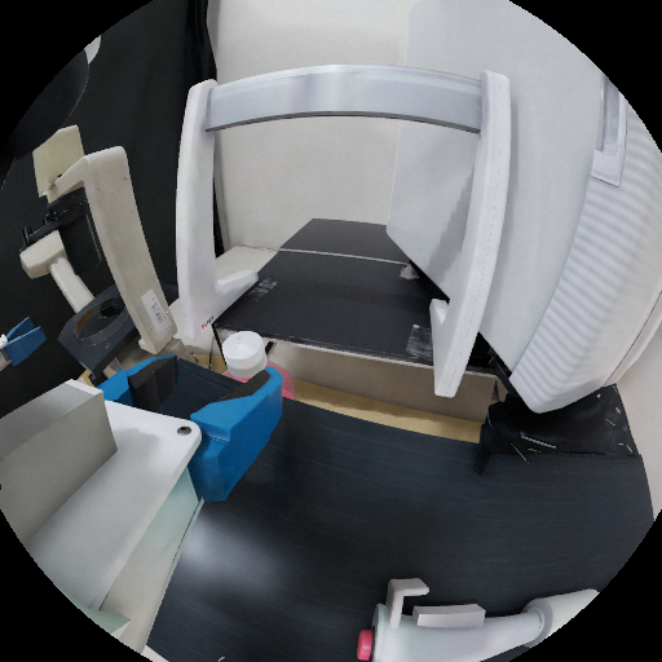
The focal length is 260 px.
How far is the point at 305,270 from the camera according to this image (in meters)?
0.414

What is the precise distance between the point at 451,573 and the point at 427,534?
0.036 metres

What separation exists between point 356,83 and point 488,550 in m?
0.363

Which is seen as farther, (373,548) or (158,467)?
(373,548)

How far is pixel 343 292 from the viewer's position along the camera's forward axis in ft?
1.181

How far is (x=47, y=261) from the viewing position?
251 mm

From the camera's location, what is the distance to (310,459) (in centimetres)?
17.7

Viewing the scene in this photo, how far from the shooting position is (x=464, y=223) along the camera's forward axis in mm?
217

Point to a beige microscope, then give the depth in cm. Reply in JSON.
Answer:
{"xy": [113, 172], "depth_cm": 13.6}

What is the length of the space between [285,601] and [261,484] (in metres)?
0.088

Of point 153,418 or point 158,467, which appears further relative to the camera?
point 153,418

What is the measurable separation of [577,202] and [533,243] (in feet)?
0.163

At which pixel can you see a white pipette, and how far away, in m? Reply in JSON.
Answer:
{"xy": [392, 617], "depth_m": 0.068}

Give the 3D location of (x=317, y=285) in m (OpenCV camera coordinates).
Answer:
(-0.020, -0.067, 0.376)

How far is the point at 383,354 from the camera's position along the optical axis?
0.268 meters

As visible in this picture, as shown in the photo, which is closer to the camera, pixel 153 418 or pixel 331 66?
pixel 153 418

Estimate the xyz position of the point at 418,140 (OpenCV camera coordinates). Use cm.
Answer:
(11.5, -25.2, 26.4)

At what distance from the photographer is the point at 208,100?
16.2 centimetres

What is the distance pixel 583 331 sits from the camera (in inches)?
4.01
